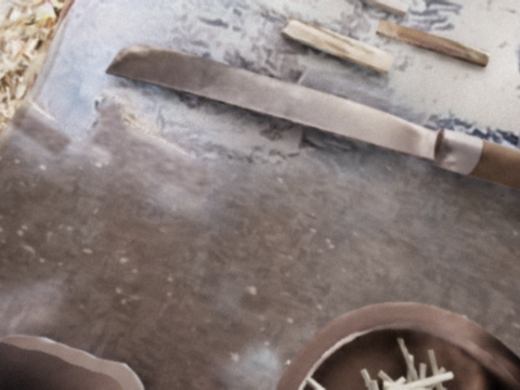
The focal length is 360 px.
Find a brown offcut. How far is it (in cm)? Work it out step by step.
Position in the image: (468, 54)
Endpoints: (378, 27), (488, 59)
Size in the image = sqrt((488 - 378)^2 + (59 - 27)^2) = 115 px
True size: about 11.3 cm
Distance = focal length * true size / size in the image = 360 * 11.3 / 115 = 35.4 cm
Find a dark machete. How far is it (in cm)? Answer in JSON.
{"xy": [353, 126], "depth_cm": 31.2}
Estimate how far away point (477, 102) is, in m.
0.345
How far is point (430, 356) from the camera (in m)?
0.100
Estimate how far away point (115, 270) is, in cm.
27.9
